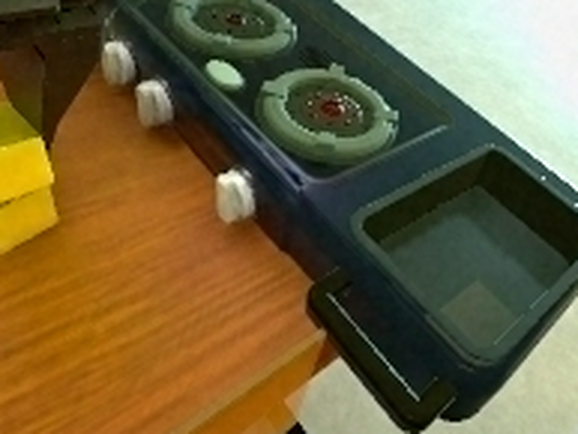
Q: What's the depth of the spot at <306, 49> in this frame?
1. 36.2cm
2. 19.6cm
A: 1. 36.2cm
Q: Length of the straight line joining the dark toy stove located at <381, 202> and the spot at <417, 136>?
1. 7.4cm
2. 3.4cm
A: 1. 7.4cm
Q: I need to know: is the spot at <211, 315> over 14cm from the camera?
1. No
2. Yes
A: 2. Yes
